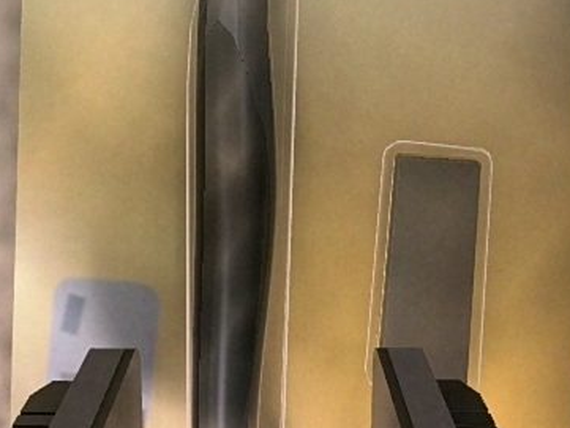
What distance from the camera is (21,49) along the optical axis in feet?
0.524

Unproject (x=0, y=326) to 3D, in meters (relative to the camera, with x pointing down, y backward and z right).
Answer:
(0.018, -0.173, -0.047)

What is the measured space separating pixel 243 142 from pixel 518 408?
0.066 metres

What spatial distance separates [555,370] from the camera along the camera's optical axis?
0.172 meters

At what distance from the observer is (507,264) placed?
168 millimetres

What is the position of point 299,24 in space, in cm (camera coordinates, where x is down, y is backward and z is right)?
(-2.9, -15.9, 0.2)

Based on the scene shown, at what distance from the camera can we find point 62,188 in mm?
165

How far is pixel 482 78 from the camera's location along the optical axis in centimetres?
16.1

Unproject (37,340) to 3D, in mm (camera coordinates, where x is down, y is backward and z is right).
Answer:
(21, -171, -40)

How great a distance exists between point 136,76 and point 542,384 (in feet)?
0.271

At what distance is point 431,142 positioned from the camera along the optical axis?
6.43 inches

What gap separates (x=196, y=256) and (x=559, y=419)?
0.068 metres

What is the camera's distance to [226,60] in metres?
0.150

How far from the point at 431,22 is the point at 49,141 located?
0.062m

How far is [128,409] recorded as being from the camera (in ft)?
0.473

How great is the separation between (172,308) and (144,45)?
42 mm

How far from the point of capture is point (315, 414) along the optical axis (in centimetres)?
17.4
